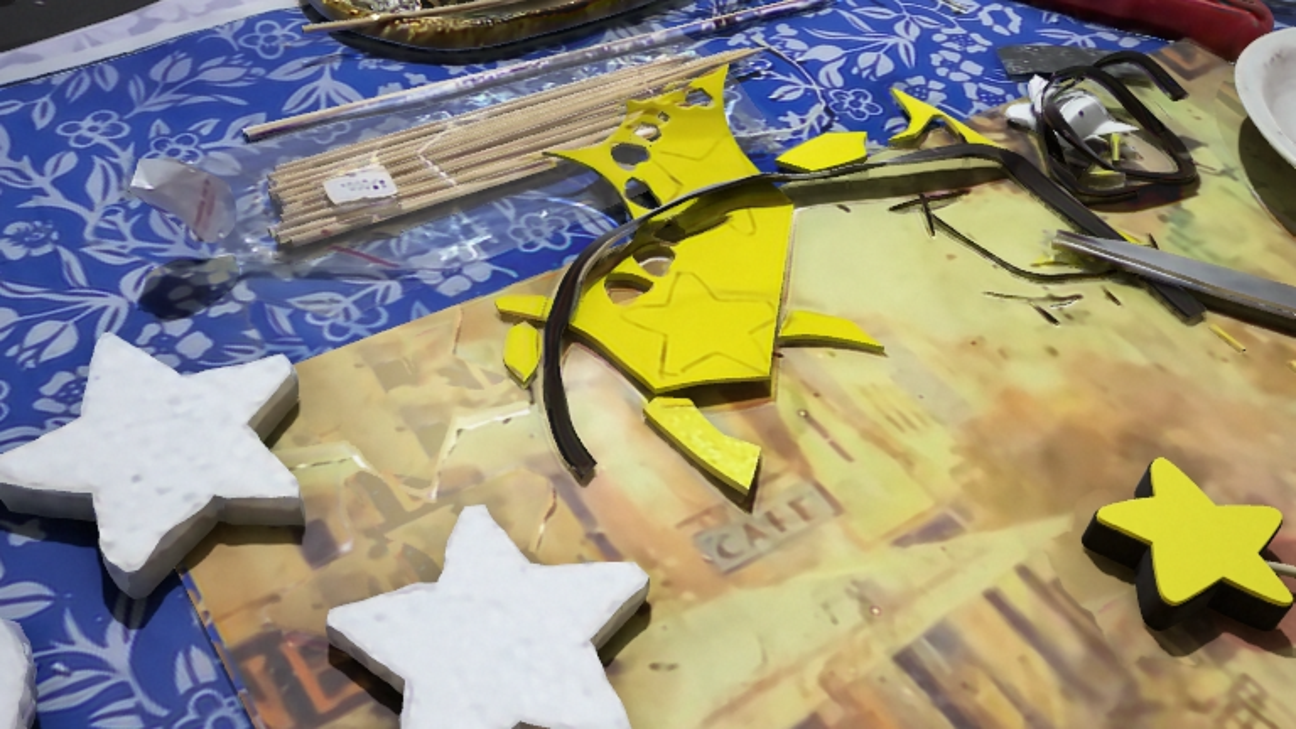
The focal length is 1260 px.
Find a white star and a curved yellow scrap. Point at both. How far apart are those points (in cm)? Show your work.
White star: at (480, 672), depth: about 29.5 cm
Curved yellow scrap: at (795, 329), depth: about 39.4 cm
Offset across the image: about 11.9 cm
Depth offset = 39.4 - 29.5 = 9.9 cm
Distance = sqrt(offset across the image^2 + depth offset^2) = sqrt(11.9^2 + 9.9^2) = 15.5 cm
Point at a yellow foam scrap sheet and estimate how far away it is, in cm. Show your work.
Position in the image: (739, 297)
Edge pixels: (592, 271), (779, 297)
Apparent size = sqrt((779 - 592)^2 + (297 - 271)^2) = 189 px
Real size: about 6.0 cm
Depth = focal length * real size / apparent size = 1260 * 6.0 / 189 = 40.0 cm
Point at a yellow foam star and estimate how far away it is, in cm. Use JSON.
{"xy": [1204, 537], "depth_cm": 33.5}
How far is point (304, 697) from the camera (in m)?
0.297
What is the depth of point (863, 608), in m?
0.328
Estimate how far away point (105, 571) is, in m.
0.318
